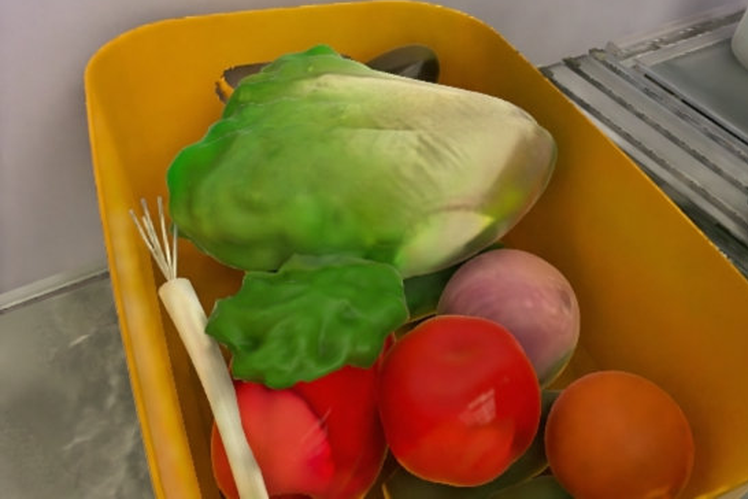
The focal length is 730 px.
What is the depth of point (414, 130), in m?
0.32
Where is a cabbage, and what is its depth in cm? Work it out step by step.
Pixel: (376, 158)
Edge pixels: (206, 134), (512, 228)
Span in pixels = sqrt((512 - 206)^2 + (228 - 134)^2) = 320 px
Physical span: about 14.1 cm
Depth = focal length * physical span / span in pixels = 730 * 14.1 / 320 = 32.2 cm
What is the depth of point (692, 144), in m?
0.54
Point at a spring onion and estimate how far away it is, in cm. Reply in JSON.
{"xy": [244, 465], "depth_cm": 25.9}
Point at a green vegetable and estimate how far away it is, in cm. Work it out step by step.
Pixel: (278, 342)
Edge pixels: (215, 339), (404, 293)
Span in pixels = sqrt((404 - 215)^2 + (339 - 293)^2) = 195 px
Physical span: about 7.7 cm
Depth = focal length * physical span / span in pixels = 730 * 7.7 / 195 = 28.8 cm
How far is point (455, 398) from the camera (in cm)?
25.9
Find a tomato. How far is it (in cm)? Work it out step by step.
Pixel: (455, 432)
Edge pixels: (458, 315), (458, 486)
Span in pixels = 486 - 315 = 171 px
Physical span: about 6.4 cm
Depth = focal length * physical span / span in pixels = 730 * 6.4 / 171 = 27.3 cm
